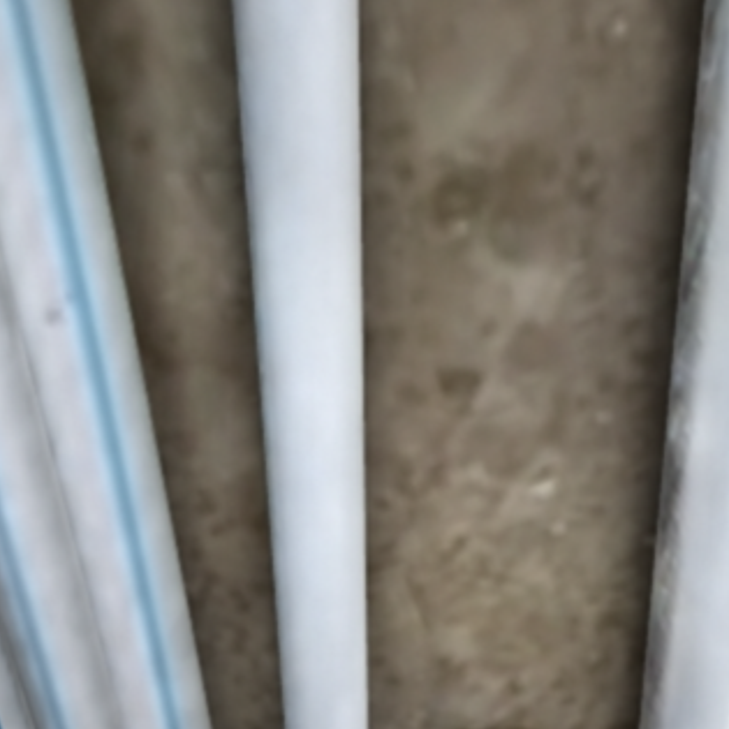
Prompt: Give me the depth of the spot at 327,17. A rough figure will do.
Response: Roughly 9 centimeters.

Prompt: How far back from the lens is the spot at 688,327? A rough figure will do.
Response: The spot at 688,327 sits about 10 centimeters away.

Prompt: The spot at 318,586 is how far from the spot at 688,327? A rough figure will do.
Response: Somewhere around 7 centimeters.

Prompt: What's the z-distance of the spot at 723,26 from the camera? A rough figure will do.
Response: The spot at 723,26 sits about 10 centimeters away.

